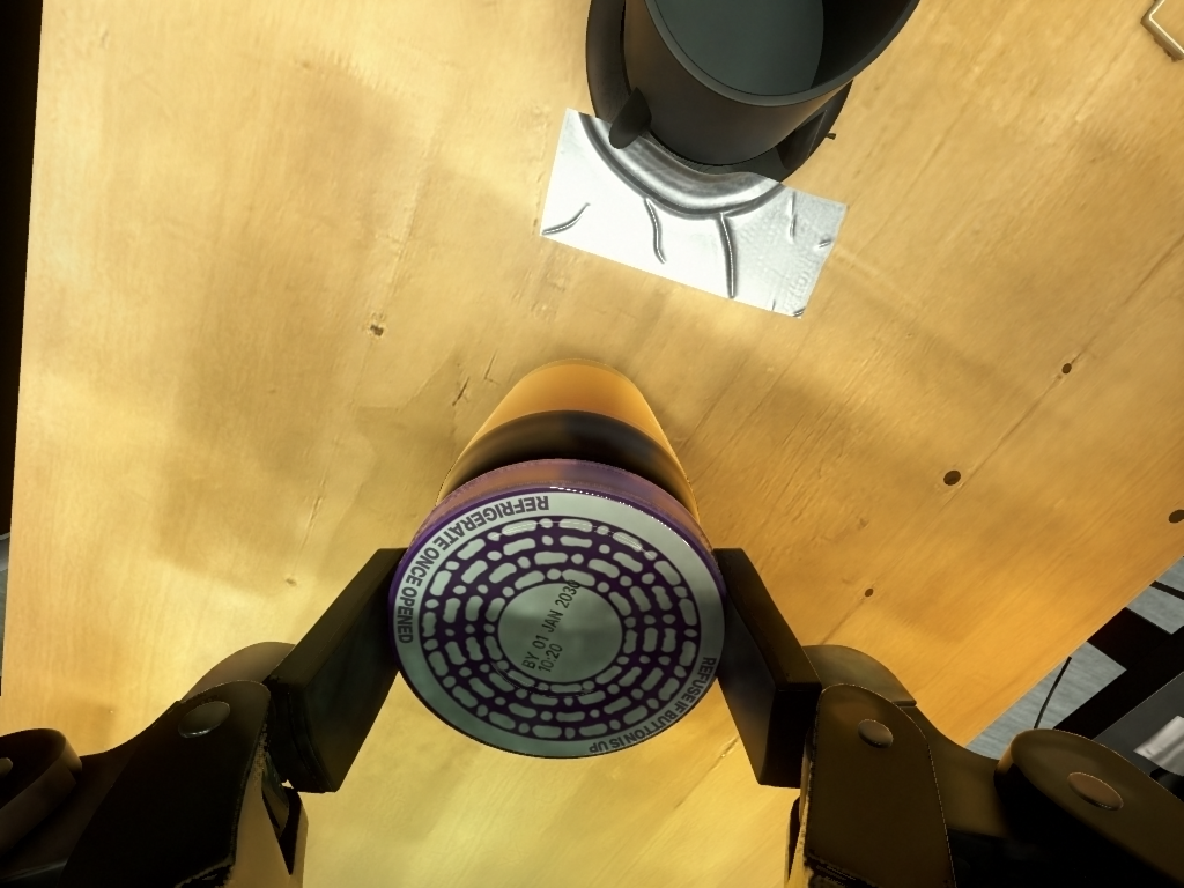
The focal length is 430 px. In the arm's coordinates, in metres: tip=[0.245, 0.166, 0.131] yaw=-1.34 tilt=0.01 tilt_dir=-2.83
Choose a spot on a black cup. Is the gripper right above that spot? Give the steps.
Black cup: at (698, 192)
Going straight down, the gripper lands at: (578, 429)
Offset right in the picture ≈ 0.050 m
Offset up in the picture ≈ 0.100 m
Picture right, in the arm's axes = (cos(yaw), sin(yaw)) = (cos(-1.34), sin(-1.34)) = (0.229, -0.973)
Picture up, in the arm's axes = (-sin(yaw), cos(yaw)) = (0.973, 0.229)
Move = offset right × picture right + offset up × picture up = 0.050 × (0.229, -0.973) + 0.100 × (0.973, 0.229) = (0.109, -0.026) m
New position = tip + move = (0.245, 0.166) + (0.109, -0.026) = (0.354, 0.140) m
Length of the move = √(0.109² + (-0.026)²) = 0.112 m
Lined up (within 0.02 m)? 0.112 ≥ 0.02, so no
